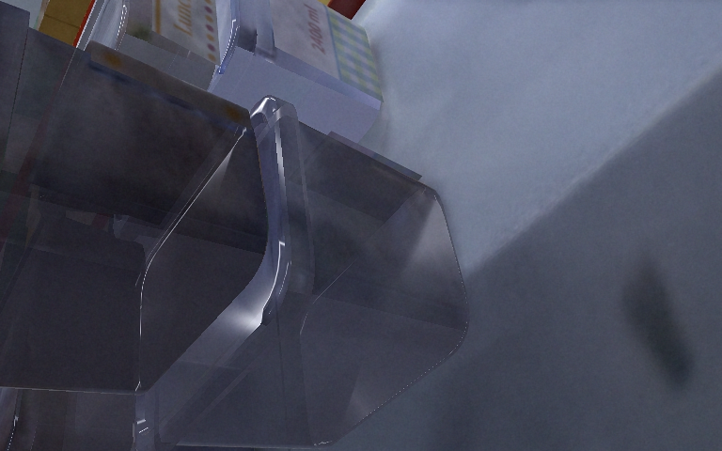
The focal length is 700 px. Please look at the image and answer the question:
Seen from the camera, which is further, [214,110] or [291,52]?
[291,52]

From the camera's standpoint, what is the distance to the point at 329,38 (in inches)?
21.52

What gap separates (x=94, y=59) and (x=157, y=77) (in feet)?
0.11

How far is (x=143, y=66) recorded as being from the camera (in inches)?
14.20

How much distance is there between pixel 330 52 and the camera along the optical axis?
0.54 m

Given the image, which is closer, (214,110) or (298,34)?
(214,110)

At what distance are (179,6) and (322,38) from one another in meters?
0.11

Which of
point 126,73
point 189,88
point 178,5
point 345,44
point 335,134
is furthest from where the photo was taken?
point 345,44

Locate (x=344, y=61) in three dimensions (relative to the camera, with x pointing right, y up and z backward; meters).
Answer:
(-0.013, 0.127, -0.540)

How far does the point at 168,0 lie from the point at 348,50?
0.475 feet

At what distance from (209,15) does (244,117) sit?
0.15 metres

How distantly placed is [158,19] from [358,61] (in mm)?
163

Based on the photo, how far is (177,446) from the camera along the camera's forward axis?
548 millimetres

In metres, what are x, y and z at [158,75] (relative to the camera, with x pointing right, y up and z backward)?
(-0.105, 0.078, -0.363)

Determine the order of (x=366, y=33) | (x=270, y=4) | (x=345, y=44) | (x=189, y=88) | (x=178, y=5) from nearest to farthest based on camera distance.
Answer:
(x=189, y=88), (x=178, y=5), (x=270, y=4), (x=345, y=44), (x=366, y=33)

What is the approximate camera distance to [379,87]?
0.55m

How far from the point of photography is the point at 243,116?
38.6 centimetres

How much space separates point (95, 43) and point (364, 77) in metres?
0.24

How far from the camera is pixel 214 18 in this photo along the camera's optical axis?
0.50 metres

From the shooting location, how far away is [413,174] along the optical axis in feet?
1.57

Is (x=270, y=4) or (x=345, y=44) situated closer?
(x=270, y=4)

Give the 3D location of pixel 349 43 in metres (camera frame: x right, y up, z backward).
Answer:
(-0.009, 0.146, -0.563)

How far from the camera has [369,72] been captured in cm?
55.6
